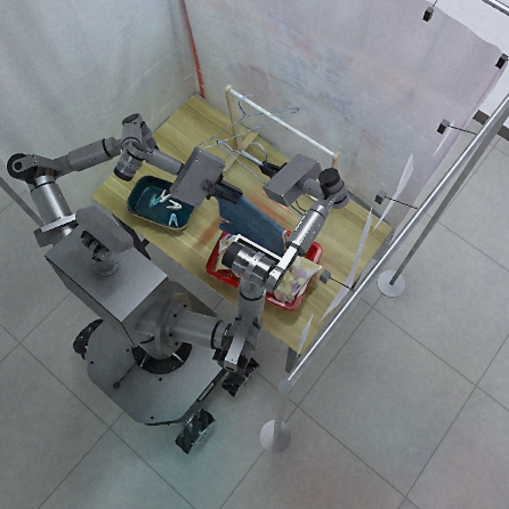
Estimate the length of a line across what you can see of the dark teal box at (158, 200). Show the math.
Actual span ≈ 25.6 cm
Opposite edges: (131, 190), (193, 214)
Span in pixels = √((193 − 131)² + (214 − 190)²) = 66 px
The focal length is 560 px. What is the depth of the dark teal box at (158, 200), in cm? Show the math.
Distance = focal length × actual span ÷ span in pixels = 560 × 25.6 ÷ 66 = 217.2 cm
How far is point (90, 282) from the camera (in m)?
1.45
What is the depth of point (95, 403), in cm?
253.1
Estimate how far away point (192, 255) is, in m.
2.05
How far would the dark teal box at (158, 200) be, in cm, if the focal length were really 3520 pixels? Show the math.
Distance = focal length × actual span ÷ span in pixels = 3520 × 25.6 ÷ 66 = 1365.3 cm
